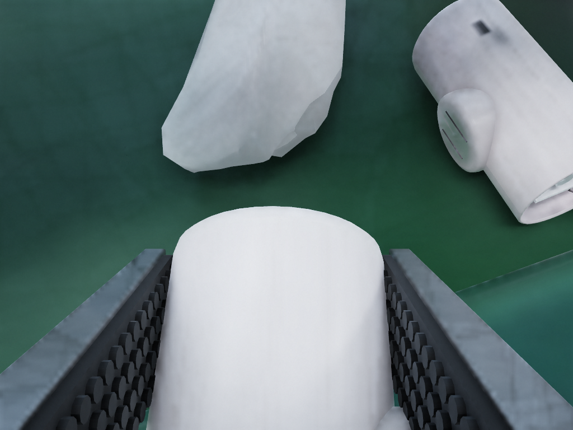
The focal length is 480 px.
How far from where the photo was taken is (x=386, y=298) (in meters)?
0.097

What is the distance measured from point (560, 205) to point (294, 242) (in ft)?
0.539

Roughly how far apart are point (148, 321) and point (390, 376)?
4.4cm

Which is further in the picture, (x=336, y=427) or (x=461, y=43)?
(x=461, y=43)

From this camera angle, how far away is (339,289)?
3.21 inches

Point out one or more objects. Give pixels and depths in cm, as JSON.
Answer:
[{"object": "white tube", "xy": [494, 125], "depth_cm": 18.4}, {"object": "packed white bag", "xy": [270, 97], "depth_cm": 15.2}]

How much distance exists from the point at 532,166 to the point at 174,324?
14.4 centimetres

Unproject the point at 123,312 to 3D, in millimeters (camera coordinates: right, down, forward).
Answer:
(-26, 15, 75)

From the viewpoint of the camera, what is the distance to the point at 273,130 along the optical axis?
6.79 inches

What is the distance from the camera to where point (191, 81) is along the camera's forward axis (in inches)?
6.77

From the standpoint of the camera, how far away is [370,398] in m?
0.077

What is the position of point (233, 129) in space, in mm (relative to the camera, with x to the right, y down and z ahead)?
(-17, -27, 152)

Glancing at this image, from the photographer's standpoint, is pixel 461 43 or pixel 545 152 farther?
pixel 461 43

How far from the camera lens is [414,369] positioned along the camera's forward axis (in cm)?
7.2

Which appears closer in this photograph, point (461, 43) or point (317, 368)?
point (317, 368)

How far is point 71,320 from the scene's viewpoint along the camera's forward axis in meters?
0.070

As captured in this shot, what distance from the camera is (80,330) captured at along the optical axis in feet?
0.220

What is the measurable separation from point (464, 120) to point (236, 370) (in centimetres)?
15.0
